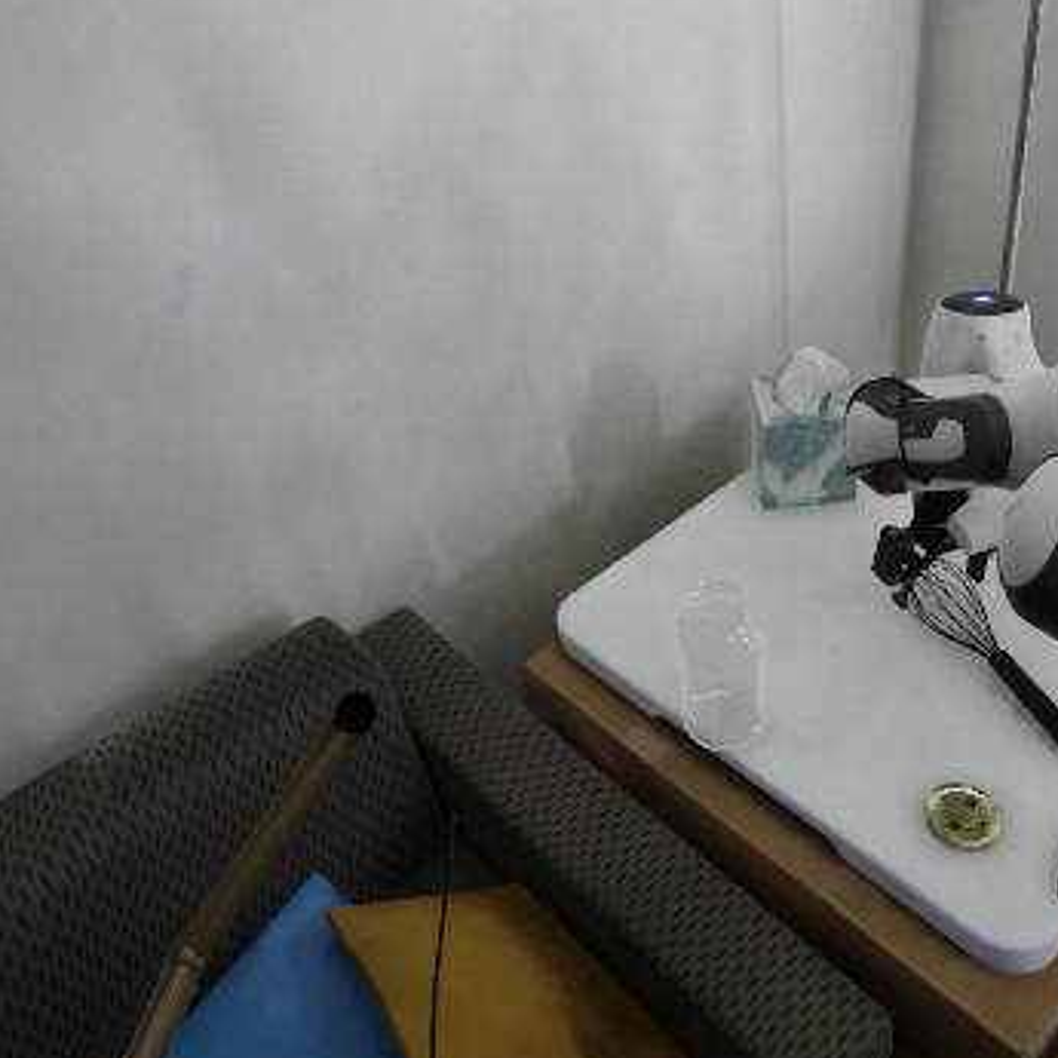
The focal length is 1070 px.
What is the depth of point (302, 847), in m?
1.101
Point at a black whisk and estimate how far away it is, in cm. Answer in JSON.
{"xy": [1025, 688], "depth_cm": 102.8}
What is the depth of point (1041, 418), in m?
0.674
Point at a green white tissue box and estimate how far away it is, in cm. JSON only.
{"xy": [814, 467], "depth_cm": 129.5}
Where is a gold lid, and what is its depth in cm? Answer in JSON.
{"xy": [973, 832], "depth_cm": 93.2}
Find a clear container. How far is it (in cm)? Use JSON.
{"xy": [709, 648], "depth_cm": 96.7}
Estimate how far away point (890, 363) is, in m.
1.951
